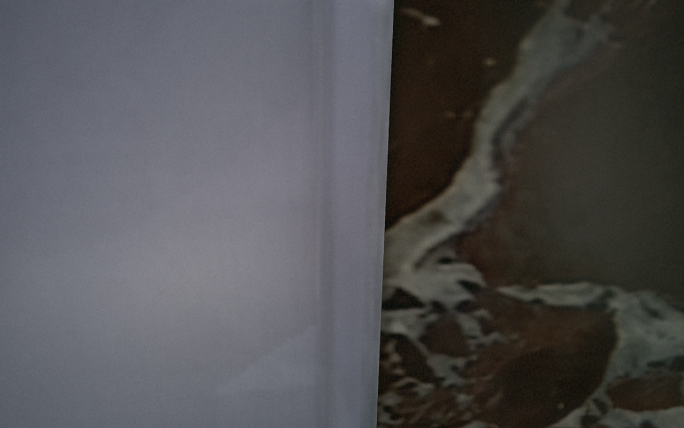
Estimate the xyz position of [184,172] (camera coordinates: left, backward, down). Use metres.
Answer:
(0.022, -0.071, -0.006)

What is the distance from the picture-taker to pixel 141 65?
0.07 m

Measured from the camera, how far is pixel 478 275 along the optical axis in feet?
0.27

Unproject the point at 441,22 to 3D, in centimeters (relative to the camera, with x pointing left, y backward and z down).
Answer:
(-1.4, -6.8, -2.6)

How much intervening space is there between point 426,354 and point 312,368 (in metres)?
0.02

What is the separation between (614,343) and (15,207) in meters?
0.10

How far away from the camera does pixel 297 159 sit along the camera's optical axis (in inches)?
2.77

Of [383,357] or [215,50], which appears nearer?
[215,50]

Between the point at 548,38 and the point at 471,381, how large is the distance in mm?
60

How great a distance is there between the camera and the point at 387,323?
86 millimetres

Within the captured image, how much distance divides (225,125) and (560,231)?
55 millimetres

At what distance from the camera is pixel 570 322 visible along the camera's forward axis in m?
0.09

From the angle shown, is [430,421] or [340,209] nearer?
[340,209]

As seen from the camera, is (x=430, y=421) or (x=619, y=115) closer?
(x=619, y=115)

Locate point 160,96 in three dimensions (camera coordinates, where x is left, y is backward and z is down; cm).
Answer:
(2.4, -6.7, -1.6)

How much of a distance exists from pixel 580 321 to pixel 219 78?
0.07 meters

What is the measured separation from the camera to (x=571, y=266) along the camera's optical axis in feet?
0.27

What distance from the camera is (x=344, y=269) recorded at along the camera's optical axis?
70mm

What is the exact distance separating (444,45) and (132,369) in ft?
0.23

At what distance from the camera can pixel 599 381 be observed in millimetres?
92

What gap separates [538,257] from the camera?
82 mm
